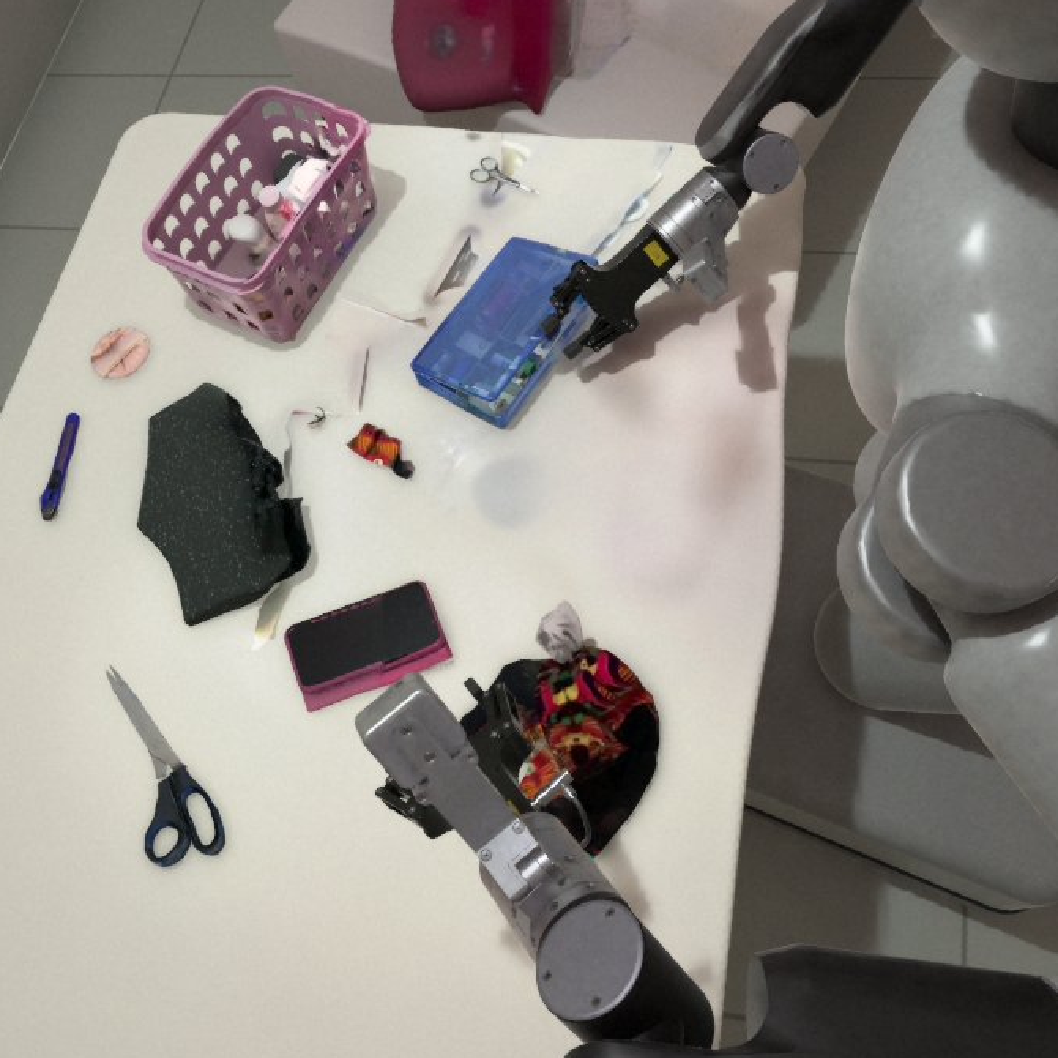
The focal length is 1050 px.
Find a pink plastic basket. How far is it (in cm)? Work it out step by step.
Location: (264, 163)
Endpoints: (200, 308), (335, 105)
Span in pixels = √((335 − 200)² + (308 − 105)²) = 244 px
Physical span ≈ 27.5 cm
Distance from the camera = focal length × physical span ÷ span in pixels = 1050 × 27.5 ÷ 244 = 118.3 cm
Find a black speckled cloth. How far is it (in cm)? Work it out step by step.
Location: (237, 538)
Endpoints: (145, 534), (282, 465)
Span in pixels = √((282 − 145)² + (534 − 465)²) = 153 px
Physical span ≈ 16.1 cm
Distance from the camera = focal length × physical span ÷ span in pixels = 1050 × 16.1 ÷ 153 = 110.5 cm
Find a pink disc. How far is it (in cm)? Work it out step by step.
Location: (128, 352)
Endpoints: (92, 367), (147, 339)
Span in pixels = √((147 − 92)² + (367 − 339)²) = 62 px
Physical span ≈ 7.0 cm
Distance from the camera = focal length × physical span ÷ span in pixels = 1050 × 7.0 ÷ 62 = 118.5 cm
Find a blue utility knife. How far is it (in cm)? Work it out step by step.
Location: (55, 478)
Endpoints: (44, 520), (75, 413)
Span in pixels = √((75 − 44)² + (520 − 413)²) = 111 px
Physical span ≈ 13.1 cm
Distance from the camera = focal length × physical span ÷ span in pixels = 1050 × 13.1 ÷ 111 = 123.9 cm
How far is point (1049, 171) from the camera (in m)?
0.558
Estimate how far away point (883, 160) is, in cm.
213.5
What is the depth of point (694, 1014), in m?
0.501
